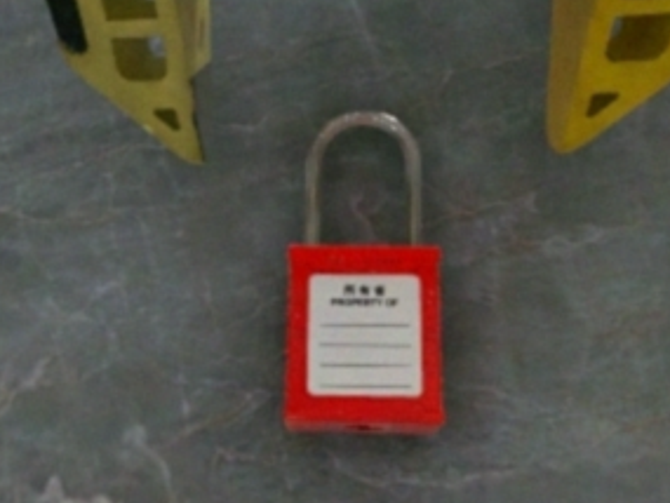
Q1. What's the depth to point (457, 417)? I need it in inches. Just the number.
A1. 8.7

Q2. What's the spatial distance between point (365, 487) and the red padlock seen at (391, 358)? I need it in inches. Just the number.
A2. 1.4

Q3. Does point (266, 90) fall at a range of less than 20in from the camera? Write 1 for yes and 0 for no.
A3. 1

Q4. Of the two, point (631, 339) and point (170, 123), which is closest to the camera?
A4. point (170, 123)

